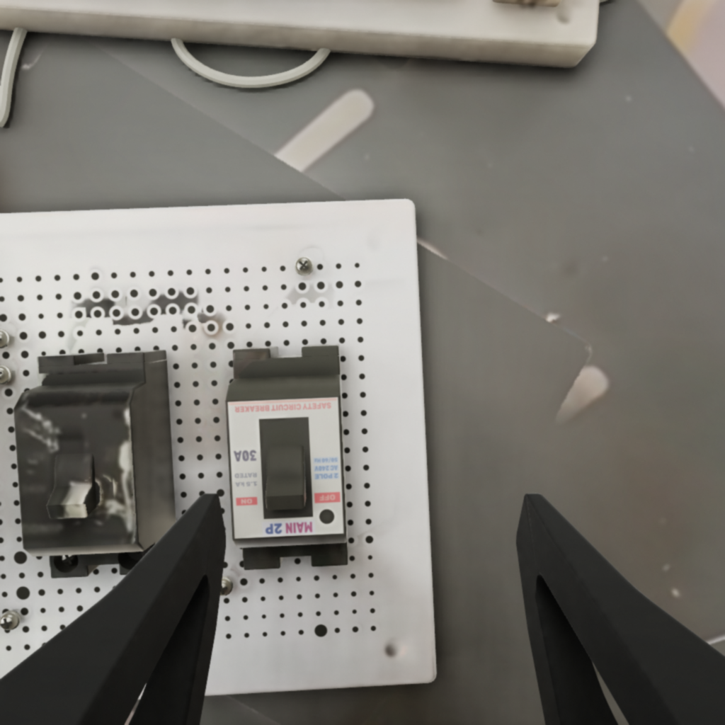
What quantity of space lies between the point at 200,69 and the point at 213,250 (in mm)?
61

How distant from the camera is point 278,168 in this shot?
8.59 inches

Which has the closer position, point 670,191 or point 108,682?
point 108,682

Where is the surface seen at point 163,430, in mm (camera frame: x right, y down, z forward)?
(-62, 21, 199)

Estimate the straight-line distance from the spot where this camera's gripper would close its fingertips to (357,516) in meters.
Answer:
0.09

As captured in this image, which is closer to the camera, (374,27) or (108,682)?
(108,682)

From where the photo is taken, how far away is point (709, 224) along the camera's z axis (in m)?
0.22

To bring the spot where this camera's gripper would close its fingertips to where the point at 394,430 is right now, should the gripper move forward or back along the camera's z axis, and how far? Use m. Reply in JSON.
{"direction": "forward", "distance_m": 0.083}

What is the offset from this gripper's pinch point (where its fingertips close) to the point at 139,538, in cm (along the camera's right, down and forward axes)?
(-6.2, 1.7, 4.6)

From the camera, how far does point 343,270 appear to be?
0.21 meters

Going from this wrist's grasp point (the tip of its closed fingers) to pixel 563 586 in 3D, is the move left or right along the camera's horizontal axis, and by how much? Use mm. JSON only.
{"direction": "right", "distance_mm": 30}

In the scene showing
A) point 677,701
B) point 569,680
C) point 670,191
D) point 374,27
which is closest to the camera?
point 677,701

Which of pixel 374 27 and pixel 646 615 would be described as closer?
pixel 646 615

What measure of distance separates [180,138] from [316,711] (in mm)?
204

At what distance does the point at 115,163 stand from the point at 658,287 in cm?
19.1

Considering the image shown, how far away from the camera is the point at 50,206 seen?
0.22 m

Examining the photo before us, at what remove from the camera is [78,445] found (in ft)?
0.56

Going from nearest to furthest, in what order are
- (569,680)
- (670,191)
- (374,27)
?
(569,680) → (374,27) → (670,191)

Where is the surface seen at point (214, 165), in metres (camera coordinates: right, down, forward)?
(-0.050, -0.067, 0.218)

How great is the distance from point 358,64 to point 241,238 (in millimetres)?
72

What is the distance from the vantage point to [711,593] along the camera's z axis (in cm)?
22.9

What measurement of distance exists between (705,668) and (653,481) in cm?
16.3

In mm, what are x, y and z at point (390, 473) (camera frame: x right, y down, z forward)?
(9, 36, 211)

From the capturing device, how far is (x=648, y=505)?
22.7 centimetres

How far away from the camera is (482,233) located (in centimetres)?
22.1

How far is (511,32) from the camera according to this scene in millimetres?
200

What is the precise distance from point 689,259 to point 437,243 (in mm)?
88
